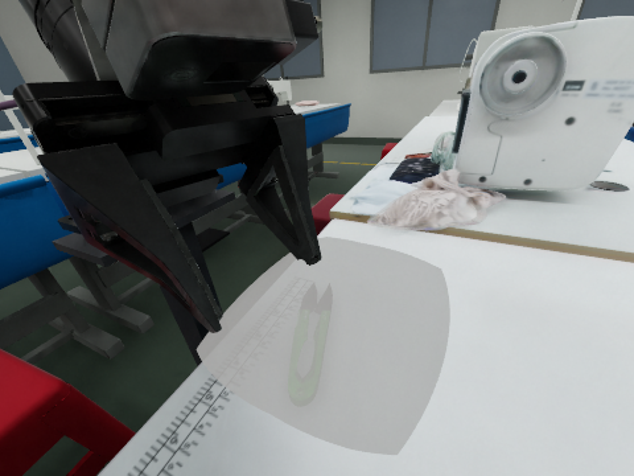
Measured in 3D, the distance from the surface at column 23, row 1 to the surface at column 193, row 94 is 114 mm.
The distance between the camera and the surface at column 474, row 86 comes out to 330 mm.
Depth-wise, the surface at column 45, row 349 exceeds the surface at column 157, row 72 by 1027 mm.
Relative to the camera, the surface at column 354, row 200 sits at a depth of 407 mm.
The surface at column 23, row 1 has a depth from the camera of 125 mm.
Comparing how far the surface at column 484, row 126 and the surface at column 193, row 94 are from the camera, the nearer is the surface at column 193, row 94.
